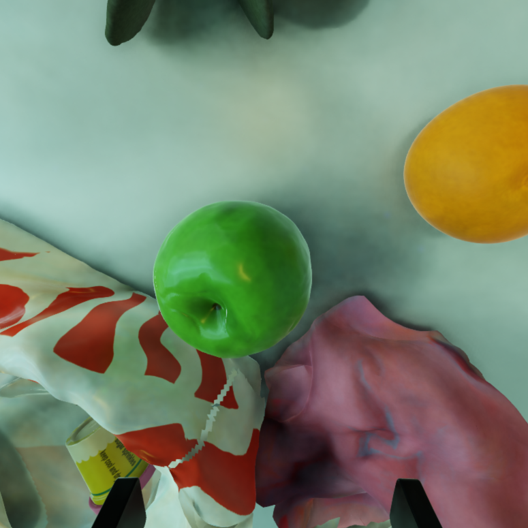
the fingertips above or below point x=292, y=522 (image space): above
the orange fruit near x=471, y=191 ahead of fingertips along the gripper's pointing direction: 1.8 inches
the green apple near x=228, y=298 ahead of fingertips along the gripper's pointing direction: 0.9 inches
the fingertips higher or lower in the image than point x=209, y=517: higher
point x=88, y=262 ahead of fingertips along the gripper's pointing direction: 4.1 inches
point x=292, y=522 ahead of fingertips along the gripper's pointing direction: 2.4 inches
